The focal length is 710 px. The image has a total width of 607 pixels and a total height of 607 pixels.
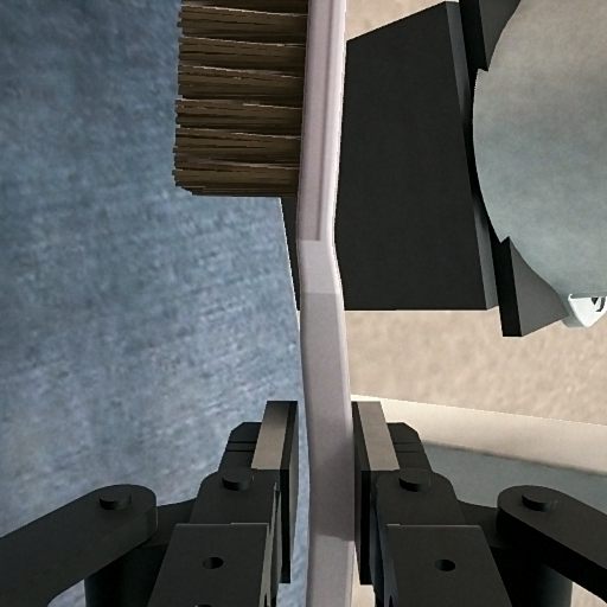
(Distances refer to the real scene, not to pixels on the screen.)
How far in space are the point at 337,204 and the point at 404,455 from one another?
0.880ft

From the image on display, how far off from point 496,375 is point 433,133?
132.7cm

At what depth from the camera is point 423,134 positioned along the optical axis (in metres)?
0.34

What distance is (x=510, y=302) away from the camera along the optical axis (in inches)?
13.18

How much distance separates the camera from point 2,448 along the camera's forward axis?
0.612 ft

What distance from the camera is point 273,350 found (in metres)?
0.25

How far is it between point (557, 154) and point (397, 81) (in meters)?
0.09

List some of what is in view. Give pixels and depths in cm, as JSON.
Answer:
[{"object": "pale pink brush", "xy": [269, 76], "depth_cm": 13.1}]

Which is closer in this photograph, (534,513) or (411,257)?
(534,513)

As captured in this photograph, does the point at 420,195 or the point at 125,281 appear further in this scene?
the point at 420,195

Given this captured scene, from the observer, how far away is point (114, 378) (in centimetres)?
20.7

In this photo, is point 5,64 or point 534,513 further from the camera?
point 5,64

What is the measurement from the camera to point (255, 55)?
5.15 inches

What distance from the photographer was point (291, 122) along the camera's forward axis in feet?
0.43

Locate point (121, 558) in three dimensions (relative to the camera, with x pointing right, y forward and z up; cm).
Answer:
(-2.7, 10.5, -3.8)

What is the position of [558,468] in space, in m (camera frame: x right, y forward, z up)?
(0.166, 0.464, -0.107)

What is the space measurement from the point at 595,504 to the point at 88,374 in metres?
0.36

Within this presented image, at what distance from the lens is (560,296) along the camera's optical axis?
35.7 cm
